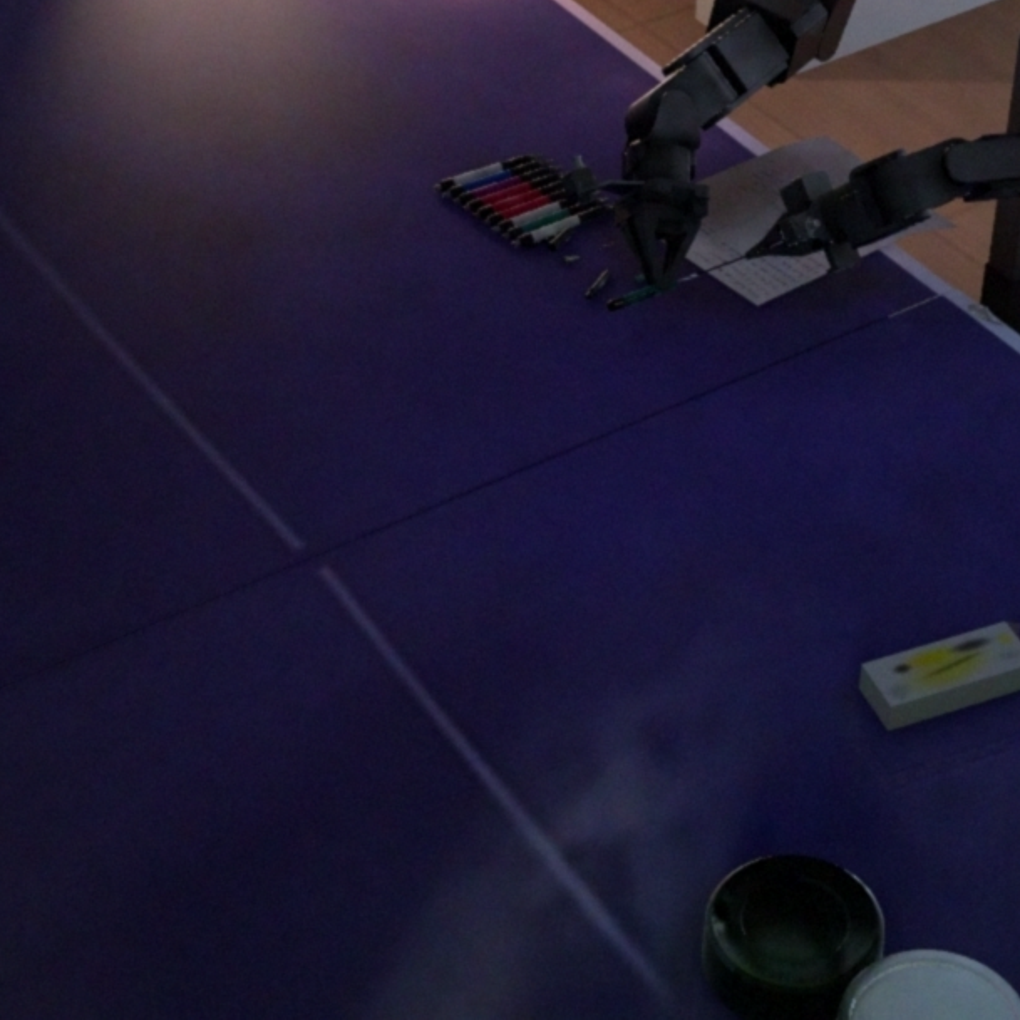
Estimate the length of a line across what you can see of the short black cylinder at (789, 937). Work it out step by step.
True span ≈ 13.6 cm
Edge pixels: (703, 937), (883, 937)
Apparent span = 883 - 703 = 180 px
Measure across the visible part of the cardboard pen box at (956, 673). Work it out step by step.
True span ≈ 6.1 cm
Edge pixels: (946, 640), (966, 706)
Apparent span = √((966 - 946)² + (706 - 640)²) = 69 px
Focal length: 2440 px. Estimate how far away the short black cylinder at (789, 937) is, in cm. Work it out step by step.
Depth = focal length × true span / apparent span = 2440 × 13.6 / 180 = 184.4 cm
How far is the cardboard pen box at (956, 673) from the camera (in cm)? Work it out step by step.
Depth = focal length × true span / apparent span = 2440 × 6.1 / 69 = 215.7 cm
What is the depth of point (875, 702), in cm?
208.9
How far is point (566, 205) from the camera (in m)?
2.669
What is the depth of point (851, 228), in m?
2.418
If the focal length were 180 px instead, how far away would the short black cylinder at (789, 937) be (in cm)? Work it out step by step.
Depth = focal length × true span / apparent span = 180 × 13.6 / 180 = 13.6 cm
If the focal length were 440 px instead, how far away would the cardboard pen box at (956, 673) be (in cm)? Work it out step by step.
Depth = focal length × true span / apparent span = 440 × 6.1 / 69 = 38.9 cm
